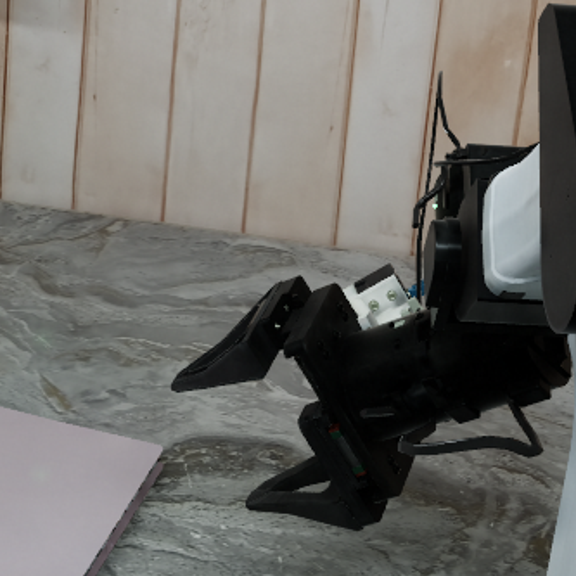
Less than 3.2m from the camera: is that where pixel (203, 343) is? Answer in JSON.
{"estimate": true}
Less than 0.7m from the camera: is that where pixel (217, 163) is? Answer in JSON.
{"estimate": false}
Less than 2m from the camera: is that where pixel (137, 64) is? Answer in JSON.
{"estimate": true}
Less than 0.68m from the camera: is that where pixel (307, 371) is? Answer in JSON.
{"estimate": false}
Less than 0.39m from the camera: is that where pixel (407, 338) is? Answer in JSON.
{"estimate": false}
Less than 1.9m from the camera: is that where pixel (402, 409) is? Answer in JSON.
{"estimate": true}
